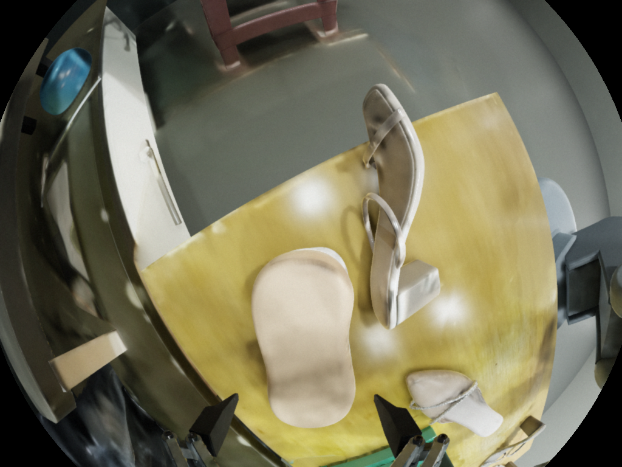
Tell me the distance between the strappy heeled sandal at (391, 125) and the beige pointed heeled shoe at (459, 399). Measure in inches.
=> 15.2 in
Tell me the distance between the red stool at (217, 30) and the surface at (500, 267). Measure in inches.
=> 35.1 in
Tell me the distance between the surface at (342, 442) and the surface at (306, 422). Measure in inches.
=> 5.2 in
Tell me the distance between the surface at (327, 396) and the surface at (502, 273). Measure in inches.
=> 12.4 in
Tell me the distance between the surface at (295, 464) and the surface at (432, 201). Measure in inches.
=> 21.1 in
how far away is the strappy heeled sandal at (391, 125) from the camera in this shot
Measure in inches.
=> 6.7 in
